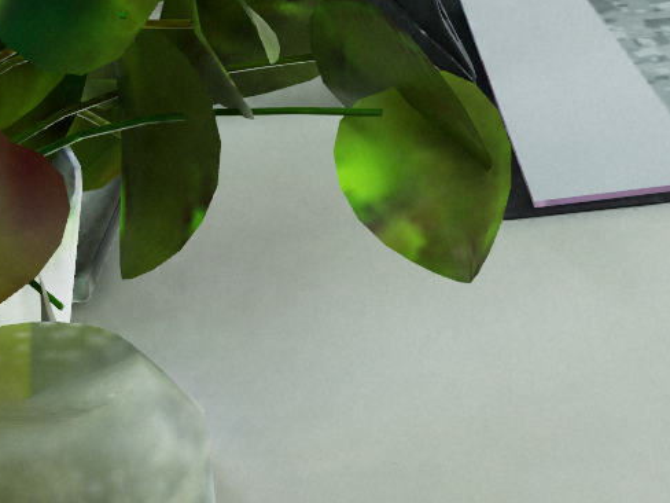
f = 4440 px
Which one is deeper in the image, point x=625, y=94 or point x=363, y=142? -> The more distant is point x=625, y=94.
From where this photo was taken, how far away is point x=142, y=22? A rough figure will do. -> It's 1.2 metres away.
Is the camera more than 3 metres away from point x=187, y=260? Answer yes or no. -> no
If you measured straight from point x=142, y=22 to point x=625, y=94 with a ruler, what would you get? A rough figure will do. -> About 0.5 metres.
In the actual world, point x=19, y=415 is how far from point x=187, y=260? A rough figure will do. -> 0.6 metres
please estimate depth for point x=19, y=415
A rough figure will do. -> Its depth is about 1.0 metres.
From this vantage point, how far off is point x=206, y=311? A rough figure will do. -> Point x=206, y=311 sits about 1.5 metres away.
